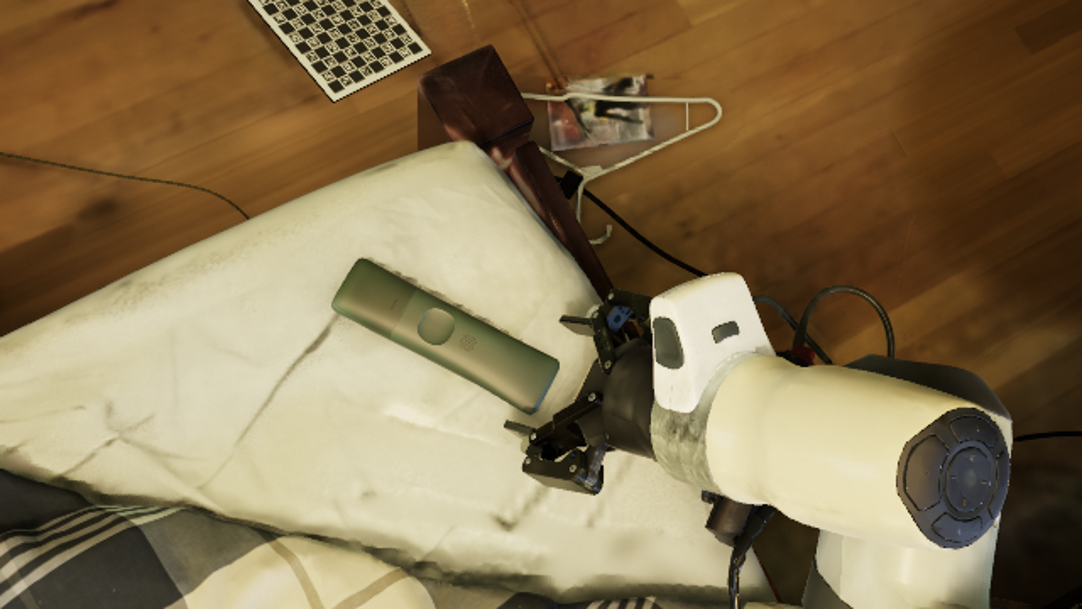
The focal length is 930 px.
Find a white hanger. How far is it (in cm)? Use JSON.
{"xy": [592, 175], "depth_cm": 146.4}
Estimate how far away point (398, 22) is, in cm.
148.3
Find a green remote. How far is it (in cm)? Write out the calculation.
Position in the image: (416, 310)
Edge pixels: (343, 281), (549, 390)
Size in the image = √((549 − 343)² + (390 − 281)²) = 233 px
True size ≈ 18.5 cm
Depth = focal length × true size / size in the image = 930 × 18.5 / 233 = 73.8 cm
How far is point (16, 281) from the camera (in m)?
1.328
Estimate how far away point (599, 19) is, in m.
1.542
